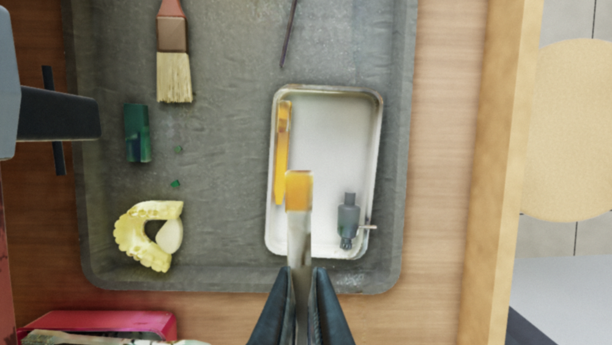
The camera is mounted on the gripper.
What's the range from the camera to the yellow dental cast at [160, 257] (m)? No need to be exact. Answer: 0.27 m
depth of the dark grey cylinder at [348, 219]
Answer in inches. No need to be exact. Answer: 10 in
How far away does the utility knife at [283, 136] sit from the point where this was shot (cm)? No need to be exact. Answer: 26 cm
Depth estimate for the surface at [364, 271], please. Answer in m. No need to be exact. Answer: 0.29 m
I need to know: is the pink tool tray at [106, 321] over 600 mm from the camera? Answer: Nope
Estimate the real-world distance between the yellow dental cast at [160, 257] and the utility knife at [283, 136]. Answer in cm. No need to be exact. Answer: 16 cm
